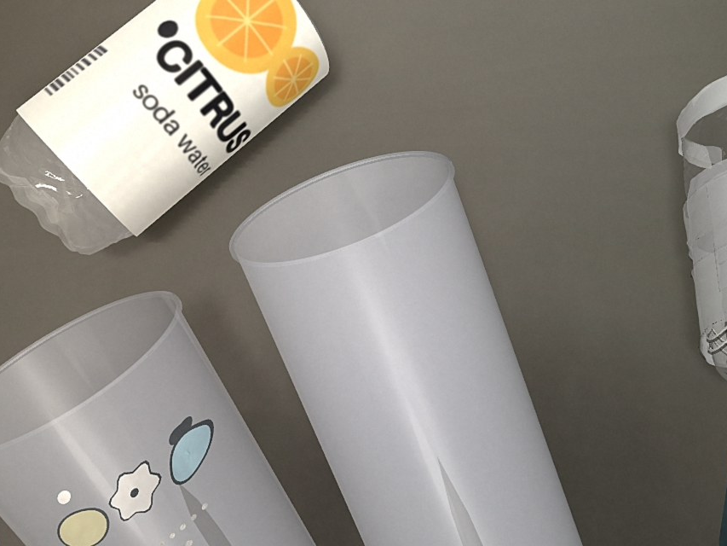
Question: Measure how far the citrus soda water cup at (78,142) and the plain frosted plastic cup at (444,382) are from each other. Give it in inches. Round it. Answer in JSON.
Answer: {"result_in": 6}

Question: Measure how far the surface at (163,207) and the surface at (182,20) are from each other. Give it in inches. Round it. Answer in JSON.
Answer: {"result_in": 3}

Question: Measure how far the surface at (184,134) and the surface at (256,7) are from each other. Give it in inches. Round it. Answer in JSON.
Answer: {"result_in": 2}

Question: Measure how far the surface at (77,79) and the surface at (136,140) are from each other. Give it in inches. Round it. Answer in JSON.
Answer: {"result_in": 1}

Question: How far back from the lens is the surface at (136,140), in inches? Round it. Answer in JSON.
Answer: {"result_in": 10}

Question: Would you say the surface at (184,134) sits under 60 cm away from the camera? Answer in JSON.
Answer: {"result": true}

